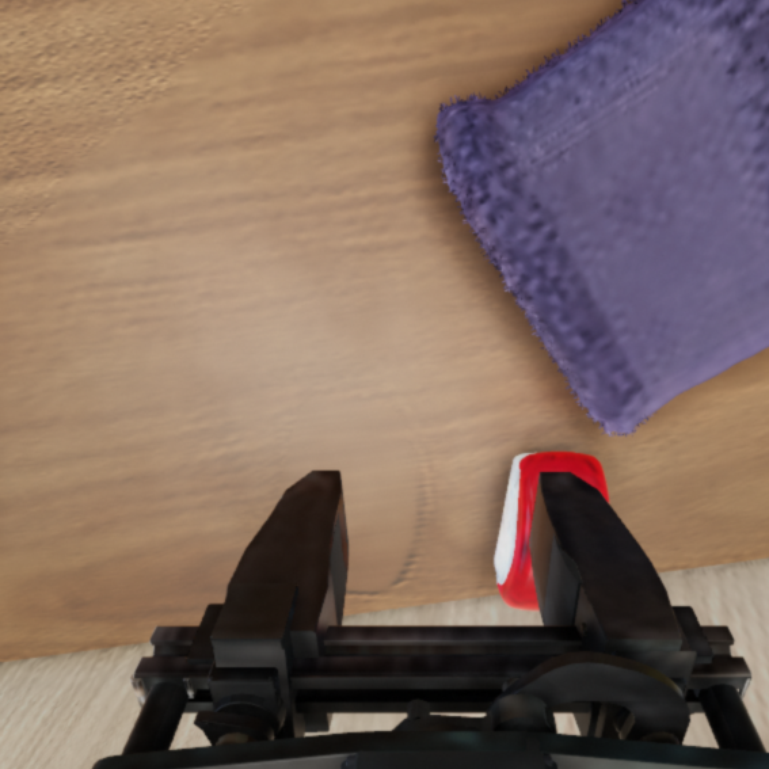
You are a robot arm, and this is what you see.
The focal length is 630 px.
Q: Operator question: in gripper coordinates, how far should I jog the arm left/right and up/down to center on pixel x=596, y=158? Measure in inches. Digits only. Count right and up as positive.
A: [1.3, 2.8]
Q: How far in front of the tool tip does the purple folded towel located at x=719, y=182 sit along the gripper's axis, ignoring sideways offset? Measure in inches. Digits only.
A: 1.6
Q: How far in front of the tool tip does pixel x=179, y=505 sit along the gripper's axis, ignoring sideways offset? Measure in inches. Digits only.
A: 2.0
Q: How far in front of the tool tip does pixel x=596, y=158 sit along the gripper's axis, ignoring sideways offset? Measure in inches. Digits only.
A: 1.5
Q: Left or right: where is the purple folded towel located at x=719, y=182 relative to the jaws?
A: right
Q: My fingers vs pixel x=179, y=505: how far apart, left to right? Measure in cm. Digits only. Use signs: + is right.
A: -8.5
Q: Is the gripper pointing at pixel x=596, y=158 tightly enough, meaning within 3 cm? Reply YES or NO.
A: NO
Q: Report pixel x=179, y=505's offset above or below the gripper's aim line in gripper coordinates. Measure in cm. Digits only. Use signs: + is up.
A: -3.7
